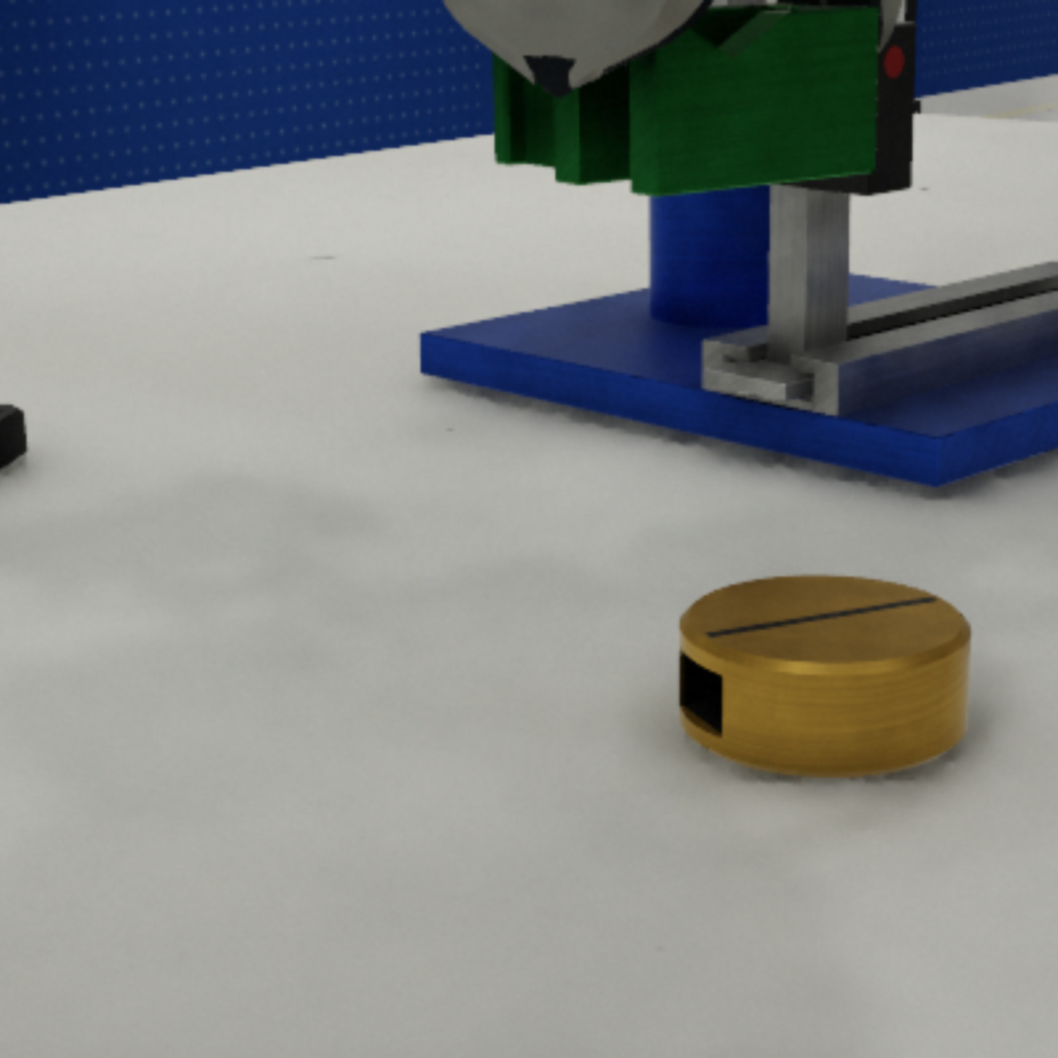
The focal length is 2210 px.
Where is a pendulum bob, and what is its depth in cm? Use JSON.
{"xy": [860, 654], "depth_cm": 29.0}
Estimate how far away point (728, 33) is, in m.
0.330
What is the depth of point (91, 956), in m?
0.246
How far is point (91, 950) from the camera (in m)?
0.248
